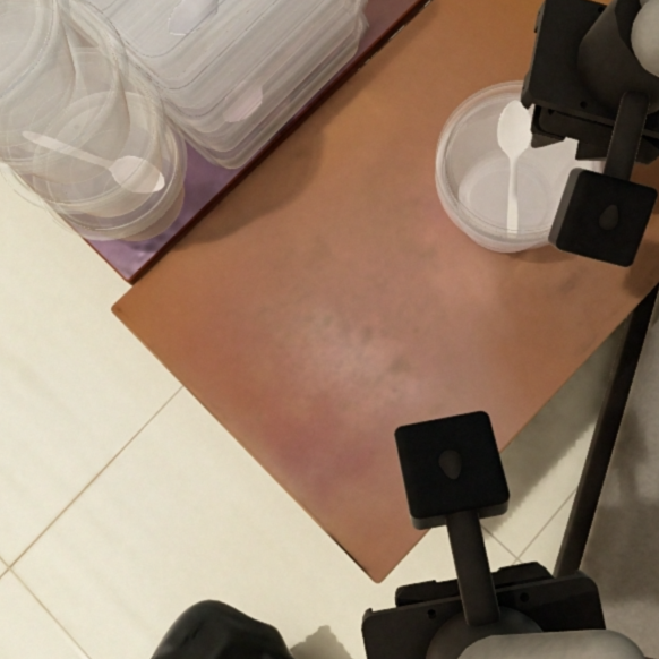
i need the depth for the point at (370, 641)
(Unit: inches)
13.5 inches
Between the point at (402, 344) and the point at (326, 279), how far is it in inches?
3.2 inches
Tell me the distance between the camera and the point at (17, 231). (Unit: inches)
39.2 inches
Tell which is farther away: the point at (402, 344) or the point at (481, 644).
The point at (402, 344)
Please compare the point at (433, 643) and the point at (326, 279) and say which is nearer to the camera.
The point at (433, 643)
Distance, the point at (433, 643) to the point at (370, 641) in inches?
1.1 inches
